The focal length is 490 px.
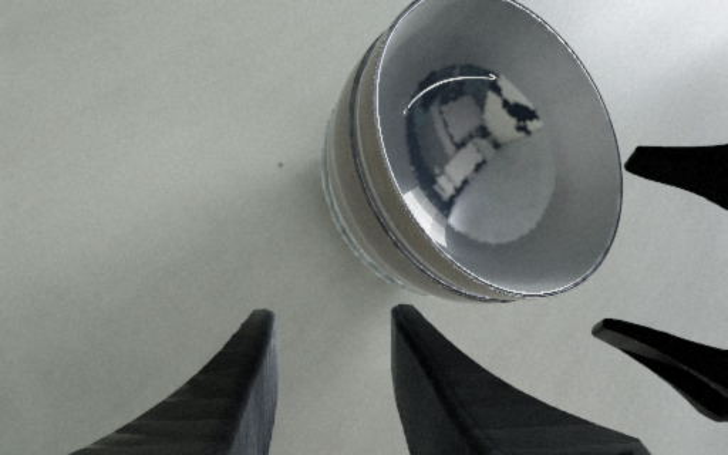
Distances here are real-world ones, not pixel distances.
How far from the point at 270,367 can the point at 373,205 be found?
9.7cm

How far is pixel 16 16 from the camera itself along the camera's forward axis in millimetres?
244

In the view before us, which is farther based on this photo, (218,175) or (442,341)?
(218,175)

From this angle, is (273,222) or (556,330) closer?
(273,222)

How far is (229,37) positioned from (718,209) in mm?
458

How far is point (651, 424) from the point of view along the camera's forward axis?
37.3 cm

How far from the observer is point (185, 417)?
0.249 feet

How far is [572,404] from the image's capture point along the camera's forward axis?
0.345 metres

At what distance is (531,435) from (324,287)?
222 mm

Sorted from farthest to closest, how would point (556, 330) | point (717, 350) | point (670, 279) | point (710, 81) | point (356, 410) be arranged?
1. point (710, 81)
2. point (670, 279)
3. point (556, 330)
4. point (356, 410)
5. point (717, 350)

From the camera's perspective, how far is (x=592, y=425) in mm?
71

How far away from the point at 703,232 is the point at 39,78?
517 millimetres

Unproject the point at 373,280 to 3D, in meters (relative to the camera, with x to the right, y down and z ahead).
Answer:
(0.006, 0.032, 0.299)

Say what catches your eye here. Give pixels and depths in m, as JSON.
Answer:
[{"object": "grey bowl", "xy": [531, 150], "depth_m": 0.276}]

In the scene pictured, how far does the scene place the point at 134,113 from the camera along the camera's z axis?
0.850ft

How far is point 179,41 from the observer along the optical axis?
276mm

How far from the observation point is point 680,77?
1.565 ft

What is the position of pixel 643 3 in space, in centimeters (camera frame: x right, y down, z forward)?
(27.0, -21.7, 47.5)
